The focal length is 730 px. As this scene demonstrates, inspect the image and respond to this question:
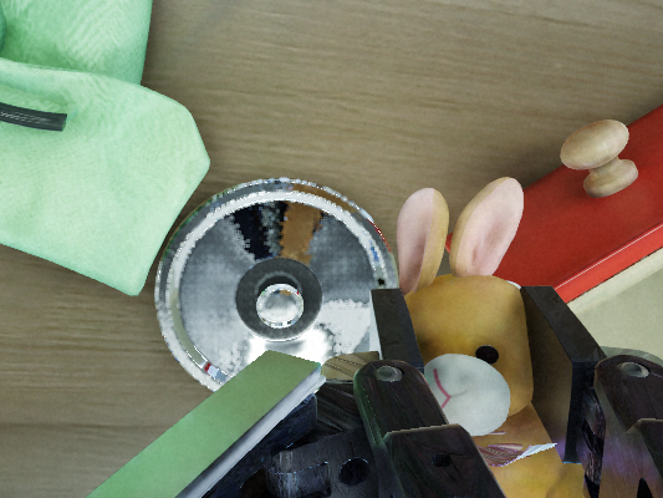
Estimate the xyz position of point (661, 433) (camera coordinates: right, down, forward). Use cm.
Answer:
(4.3, 2.4, 9.7)

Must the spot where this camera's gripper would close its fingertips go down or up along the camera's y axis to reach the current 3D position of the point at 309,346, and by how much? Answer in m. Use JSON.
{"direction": "down", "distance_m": 0.023}

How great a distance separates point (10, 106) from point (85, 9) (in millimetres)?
40

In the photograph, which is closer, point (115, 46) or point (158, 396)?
point (115, 46)

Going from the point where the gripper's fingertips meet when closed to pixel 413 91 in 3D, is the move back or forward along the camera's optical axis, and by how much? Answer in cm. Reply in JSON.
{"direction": "forward", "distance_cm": 11.4}

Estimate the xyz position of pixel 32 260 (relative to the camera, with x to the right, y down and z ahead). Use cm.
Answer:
(-11.7, 0.5, 28.4)

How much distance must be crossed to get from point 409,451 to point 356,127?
0.665 feet

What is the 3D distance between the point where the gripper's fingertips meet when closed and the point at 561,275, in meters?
0.064

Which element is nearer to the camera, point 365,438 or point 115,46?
point 365,438

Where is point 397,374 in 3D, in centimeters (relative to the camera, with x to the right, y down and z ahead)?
(1.1, 2.1, 12.2)

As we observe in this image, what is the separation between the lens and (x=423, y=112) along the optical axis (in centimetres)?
28.5

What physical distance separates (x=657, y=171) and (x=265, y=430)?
18.9 cm

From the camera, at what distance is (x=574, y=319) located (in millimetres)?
148

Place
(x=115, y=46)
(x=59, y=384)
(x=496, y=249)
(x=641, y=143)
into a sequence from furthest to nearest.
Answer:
(x=59, y=384) > (x=641, y=143) > (x=115, y=46) > (x=496, y=249)

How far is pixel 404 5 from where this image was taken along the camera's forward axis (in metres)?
0.272

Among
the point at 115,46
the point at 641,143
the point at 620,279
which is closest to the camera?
the point at 620,279

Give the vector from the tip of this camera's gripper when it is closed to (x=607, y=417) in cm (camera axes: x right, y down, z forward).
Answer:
(1.4, 0.8, -5.4)

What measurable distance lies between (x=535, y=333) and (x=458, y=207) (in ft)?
0.490

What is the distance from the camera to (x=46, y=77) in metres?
0.240

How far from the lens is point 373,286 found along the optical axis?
0.304 metres

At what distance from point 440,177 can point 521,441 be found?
157 millimetres

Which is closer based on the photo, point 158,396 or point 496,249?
point 496,249

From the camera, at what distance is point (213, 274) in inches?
11.51

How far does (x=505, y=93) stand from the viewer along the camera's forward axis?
287mm

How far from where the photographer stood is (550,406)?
0.145m

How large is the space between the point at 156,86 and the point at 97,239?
61 millimetres

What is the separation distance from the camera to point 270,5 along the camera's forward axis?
0.875 feet
